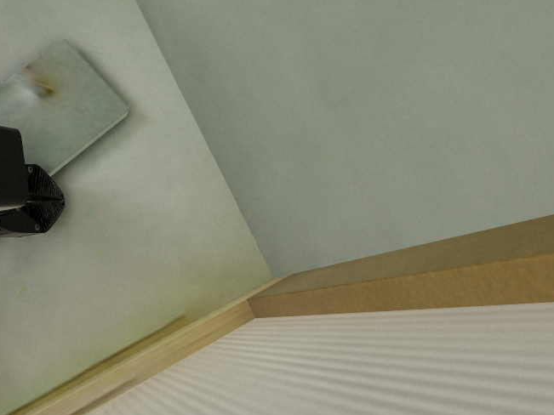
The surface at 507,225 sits 30.9 cm from the camera.
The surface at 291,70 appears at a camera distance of 42.9 cm.
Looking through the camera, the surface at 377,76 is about 35.1 cm away.
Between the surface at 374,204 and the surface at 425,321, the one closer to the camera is the surface at 425,321.
